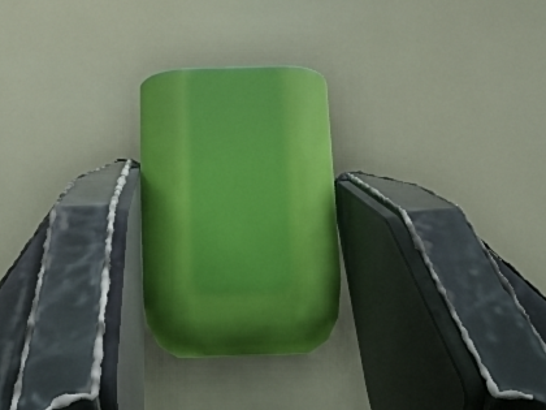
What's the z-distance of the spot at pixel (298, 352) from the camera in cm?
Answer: 9.6 cm.
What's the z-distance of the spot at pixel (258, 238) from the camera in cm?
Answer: 9.5 cm.
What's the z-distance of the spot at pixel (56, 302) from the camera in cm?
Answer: 6.4 cm.
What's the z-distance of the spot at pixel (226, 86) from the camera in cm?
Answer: 10.0 cm.
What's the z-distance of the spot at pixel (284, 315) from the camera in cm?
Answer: 9.4 cm.
